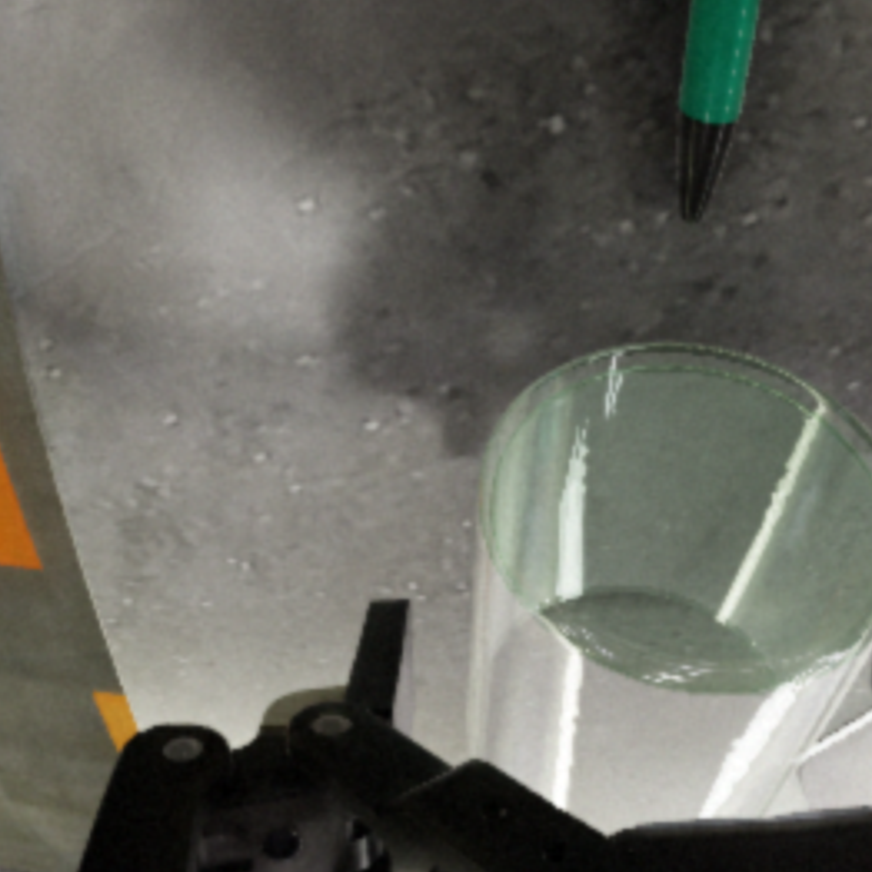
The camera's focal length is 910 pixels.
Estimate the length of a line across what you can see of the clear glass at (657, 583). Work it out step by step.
True span: about 7.1 cm
Edge pixels: (466, 487), (851, 680)
Span in the image = sqrt((851 - 466)^2 + (680 - 487)^2) = 431 px
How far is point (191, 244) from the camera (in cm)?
15.9
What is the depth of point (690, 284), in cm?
16.6
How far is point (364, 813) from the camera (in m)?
0.097
